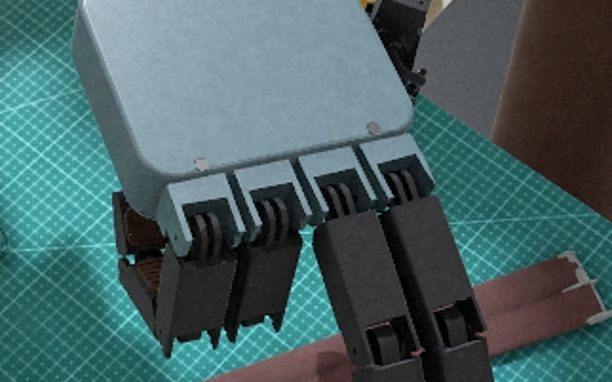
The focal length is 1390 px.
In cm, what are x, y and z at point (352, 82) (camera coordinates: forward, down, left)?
(51.1, -4.0, -1.7)

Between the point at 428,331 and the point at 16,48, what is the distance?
0.357 m

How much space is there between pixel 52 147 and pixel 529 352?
0.264 m

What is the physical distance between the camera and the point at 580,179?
1.140 meters

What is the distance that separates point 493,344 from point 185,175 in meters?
0.243

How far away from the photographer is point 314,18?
0.524 meters

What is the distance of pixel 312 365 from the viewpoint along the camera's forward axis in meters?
0.654

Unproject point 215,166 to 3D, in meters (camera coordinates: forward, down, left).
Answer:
(0.477, -0.008, 0.031)

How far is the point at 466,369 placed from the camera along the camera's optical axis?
1.609 feet

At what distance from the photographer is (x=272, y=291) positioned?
50.2 cm

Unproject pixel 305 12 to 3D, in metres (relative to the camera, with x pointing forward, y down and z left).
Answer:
(0.524, -0.067, 0.000)

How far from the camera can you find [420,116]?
0.737 meters

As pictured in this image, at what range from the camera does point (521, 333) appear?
66.6cm

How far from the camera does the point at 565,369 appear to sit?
2.176 ft

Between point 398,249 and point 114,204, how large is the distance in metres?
0.119

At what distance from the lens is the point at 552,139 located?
1.116 m
